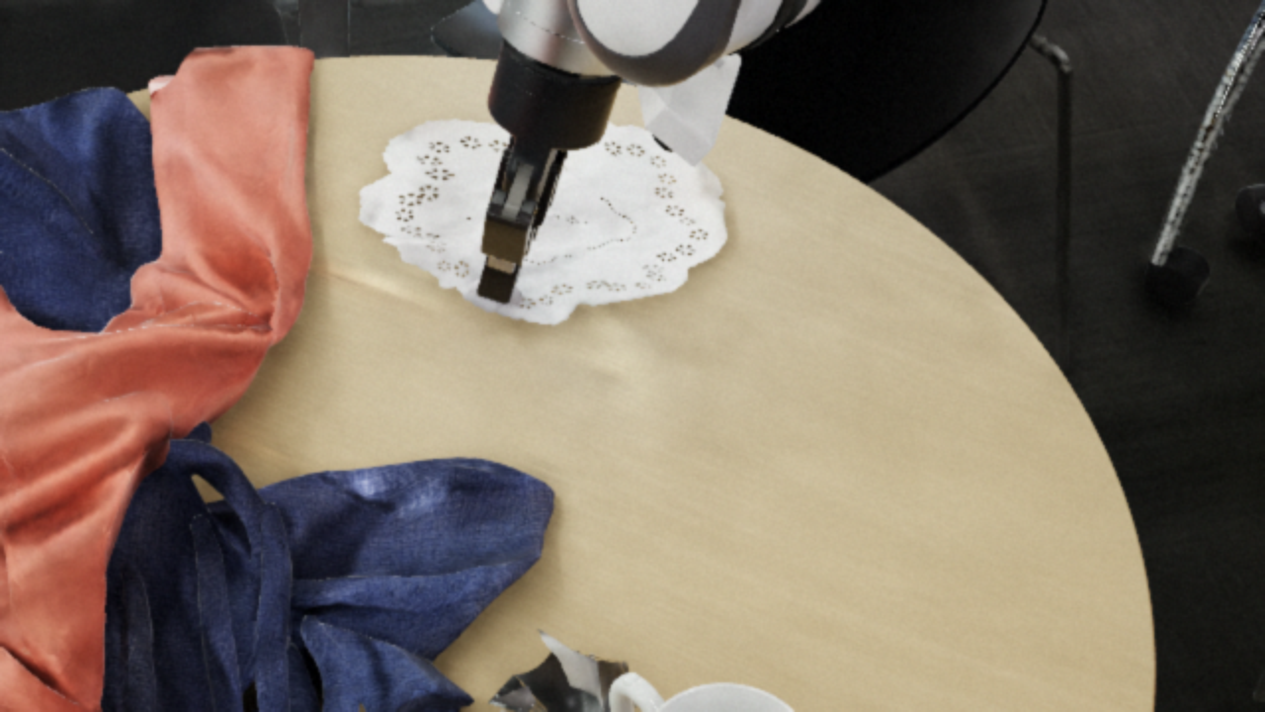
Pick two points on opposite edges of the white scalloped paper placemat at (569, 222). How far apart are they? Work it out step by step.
Real size ≈ 24.3 cm
Edge pixels: (360, 217), (725, 227)
Apparent size = √((725 − 360)² + (227 − 217)²) = 365 px
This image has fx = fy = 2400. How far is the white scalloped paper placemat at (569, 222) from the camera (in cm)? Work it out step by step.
Depth = focal length × real size / apparent size = 2400 × 24.3 / 365 = 159.8 cm
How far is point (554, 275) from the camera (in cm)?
154.0
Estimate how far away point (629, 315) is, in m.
1.559
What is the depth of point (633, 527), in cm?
143.9
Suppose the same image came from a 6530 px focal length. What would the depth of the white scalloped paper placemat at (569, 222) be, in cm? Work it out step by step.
Depth = focal length × real size / apparent size = 6530 × 24.3 / 365 = 434.7 cm
